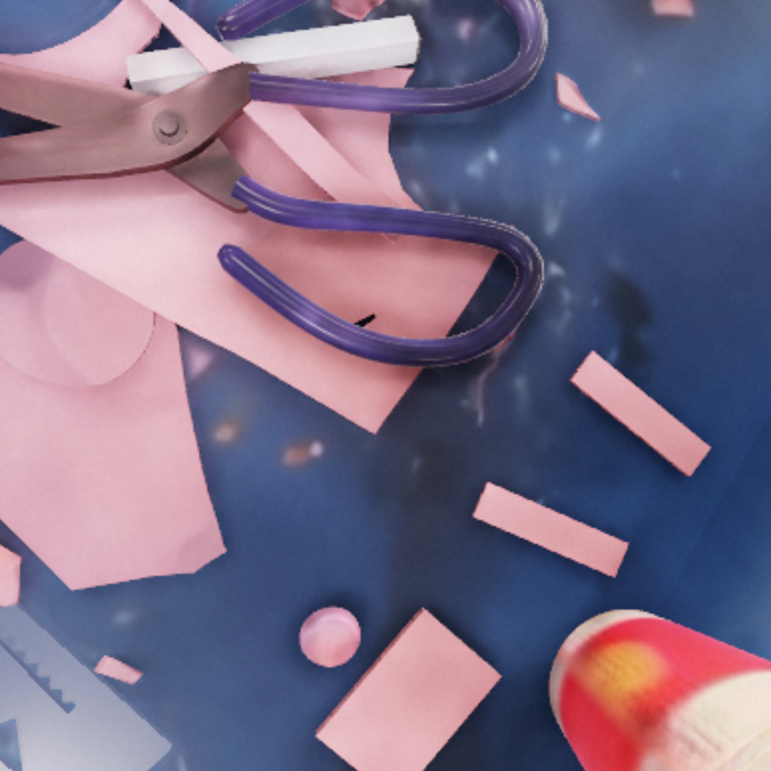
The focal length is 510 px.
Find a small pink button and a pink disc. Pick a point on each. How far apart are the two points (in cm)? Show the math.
Small pink button: pixel (327, 634), depth ≈ 16.0 cm
Pink disc: pixel (22, 315), depth ≈ 15.5 cm
Gap across the image ≈ 13.7 cm
Depth gap = 16.0 - 15.5 = 0.5 cm
Total distance = √(gap across the image² + depth gap²) = √(13.7² + 0.5²) = 13.7 cm
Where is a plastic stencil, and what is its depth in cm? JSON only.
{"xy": [80, 736], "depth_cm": 15.9}
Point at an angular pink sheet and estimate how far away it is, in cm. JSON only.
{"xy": [80, 461], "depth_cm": 15.9}
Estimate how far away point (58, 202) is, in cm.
15.5
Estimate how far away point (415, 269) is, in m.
0.165
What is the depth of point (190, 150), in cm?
14.8
